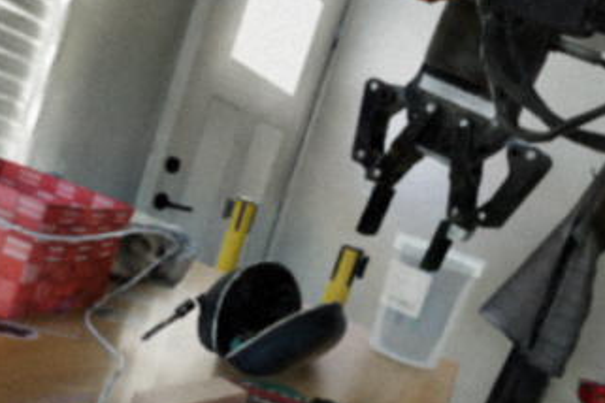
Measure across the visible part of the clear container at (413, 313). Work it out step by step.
Physical size ≈ 9.3 cm
Edges: (382, 290), (459, 317)
Size in pixels = √((459 − 382)² + (317 − 290)²) = 82 px
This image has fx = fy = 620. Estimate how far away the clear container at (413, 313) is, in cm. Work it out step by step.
Depth = focal length × physical size / size in pixels = 620 × 9.3 / 82 = 70.3 cm
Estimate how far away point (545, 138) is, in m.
0.204
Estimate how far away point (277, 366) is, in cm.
47.6
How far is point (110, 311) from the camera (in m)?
0.512
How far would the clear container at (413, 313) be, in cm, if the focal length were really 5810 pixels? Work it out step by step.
Depth = focal length × physical size / size in pixels = 5810 × 9.3 / 82 = 658.9 cm
